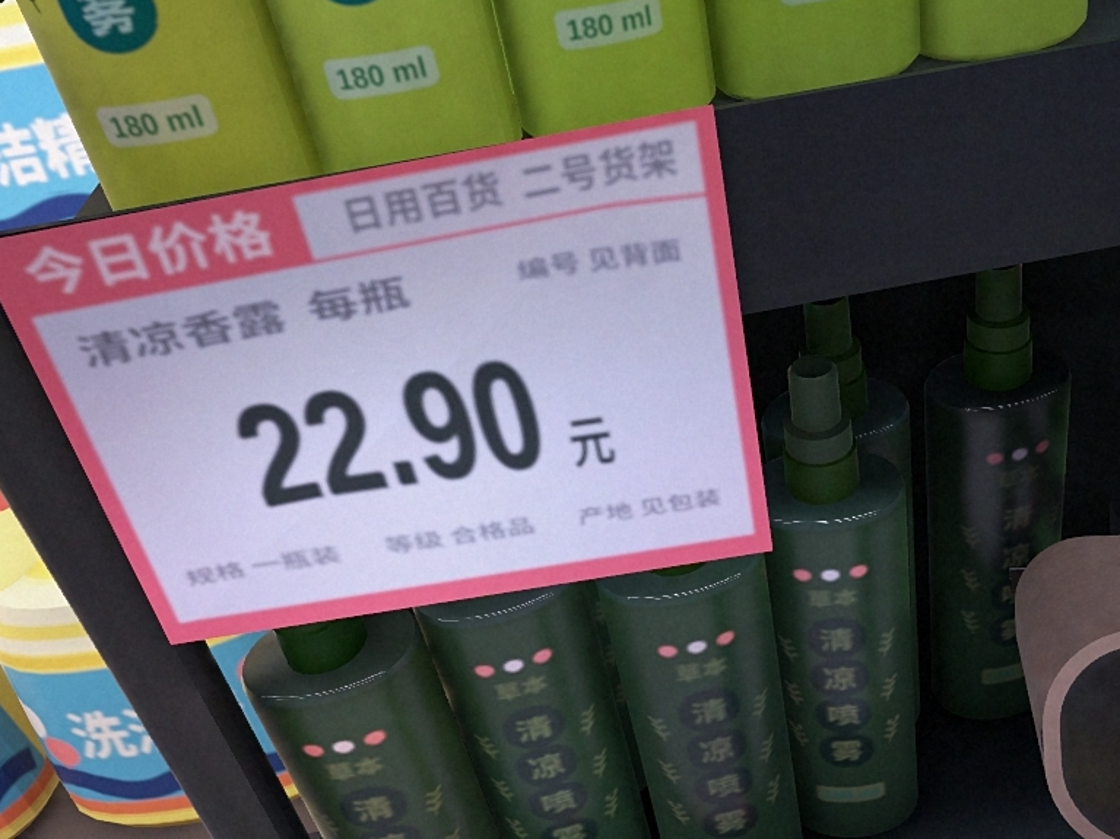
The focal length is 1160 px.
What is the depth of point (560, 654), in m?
0.350
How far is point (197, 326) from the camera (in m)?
0.230
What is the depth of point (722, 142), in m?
0.230
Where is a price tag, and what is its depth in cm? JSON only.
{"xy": [476, 364], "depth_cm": 24.2}
